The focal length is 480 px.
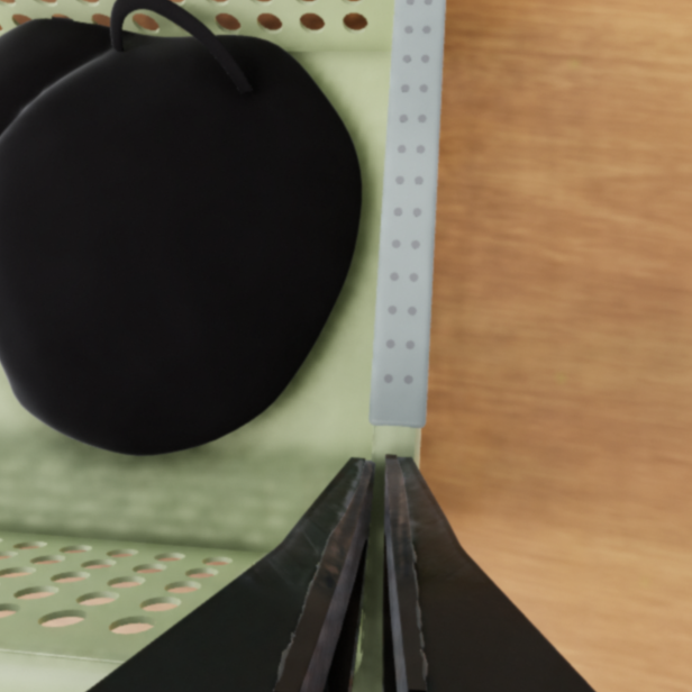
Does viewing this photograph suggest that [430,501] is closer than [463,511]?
Yes

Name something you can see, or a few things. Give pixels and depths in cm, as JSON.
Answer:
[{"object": "black cloth", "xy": [197, 179], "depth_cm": 15.8}]

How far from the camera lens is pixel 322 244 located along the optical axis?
0.535 ft

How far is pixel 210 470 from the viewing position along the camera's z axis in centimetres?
17.2

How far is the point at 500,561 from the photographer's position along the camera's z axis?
15.7cm

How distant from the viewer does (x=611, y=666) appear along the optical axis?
0.481ft

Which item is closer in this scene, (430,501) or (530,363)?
(430,501)

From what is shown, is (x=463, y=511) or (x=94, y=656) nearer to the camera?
(x=94, y=656)

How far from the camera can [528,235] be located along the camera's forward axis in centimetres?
17.4

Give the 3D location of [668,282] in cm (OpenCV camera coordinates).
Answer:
(11.5, -2.3, 16.4)

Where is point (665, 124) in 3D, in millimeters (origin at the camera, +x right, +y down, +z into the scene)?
(119, -83, 174)

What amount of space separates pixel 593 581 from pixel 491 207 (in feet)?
0.445

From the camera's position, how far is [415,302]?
9.2cm

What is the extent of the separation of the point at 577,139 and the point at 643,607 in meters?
0.166

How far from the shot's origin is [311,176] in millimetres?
166

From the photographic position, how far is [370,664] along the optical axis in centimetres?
8.3

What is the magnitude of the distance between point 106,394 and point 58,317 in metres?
0.027

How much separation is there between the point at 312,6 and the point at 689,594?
0.779 feet
